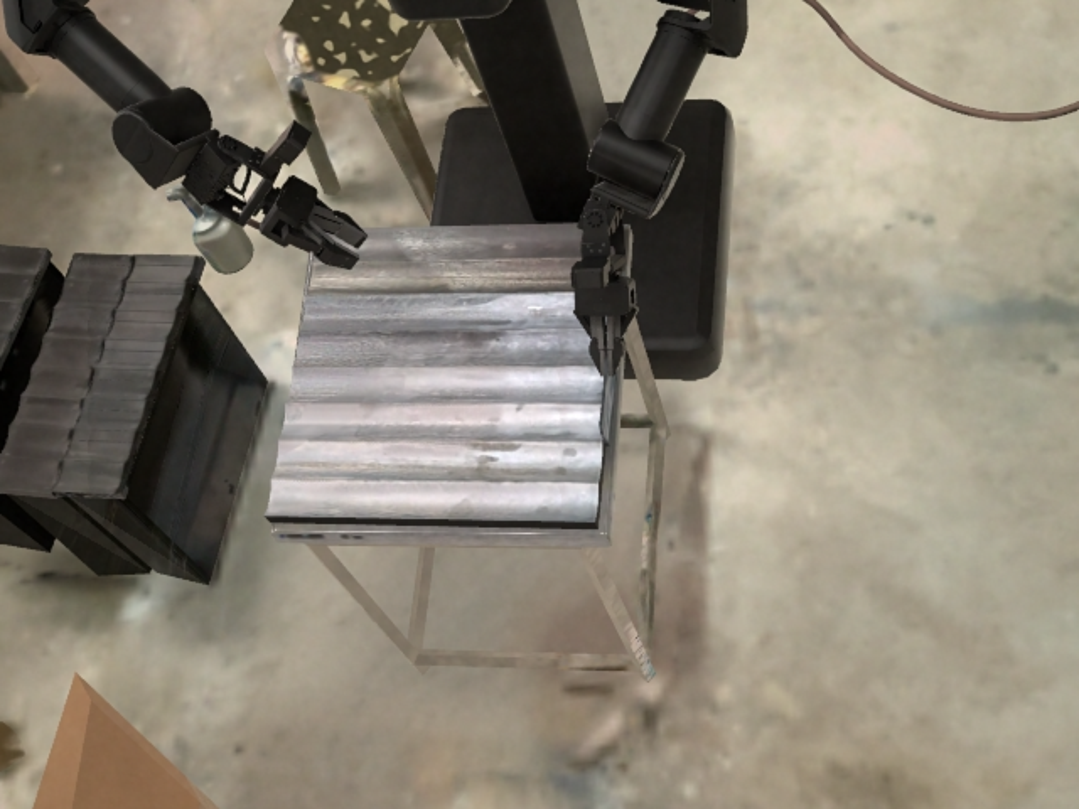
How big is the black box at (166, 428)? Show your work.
Actual span ≈ 49.0 cm
Edges: (127, 547), (210, 298)
Span in the image = √((210 - 127)² + (547 - 298)²) = 262 px
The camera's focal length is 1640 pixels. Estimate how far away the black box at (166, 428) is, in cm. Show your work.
Depth = focal length · actual span / span in the image = 1640 · 49.0 / 262 = 306.7 cm
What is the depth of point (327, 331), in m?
2.48
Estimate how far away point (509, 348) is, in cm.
240.7
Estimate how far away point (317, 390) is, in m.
2.44
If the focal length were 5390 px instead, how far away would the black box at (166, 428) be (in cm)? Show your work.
Depth = focal length · actual span / span in the image = 5390 · 49.0 / 262 = 1008.1 cm
